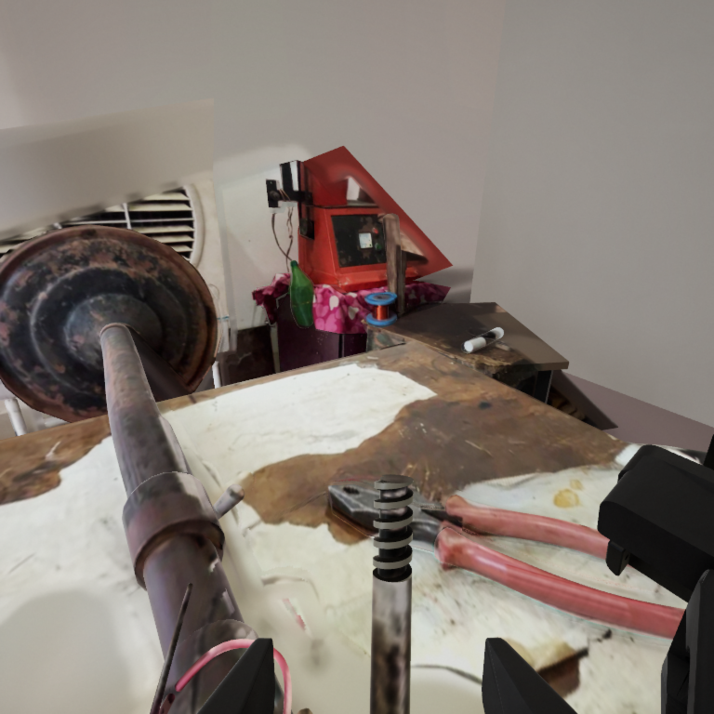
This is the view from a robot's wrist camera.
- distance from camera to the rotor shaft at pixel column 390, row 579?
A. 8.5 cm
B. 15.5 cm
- A.
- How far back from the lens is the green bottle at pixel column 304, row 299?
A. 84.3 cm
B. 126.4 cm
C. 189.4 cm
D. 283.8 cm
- C.
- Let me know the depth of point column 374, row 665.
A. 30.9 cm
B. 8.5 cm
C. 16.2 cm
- B.
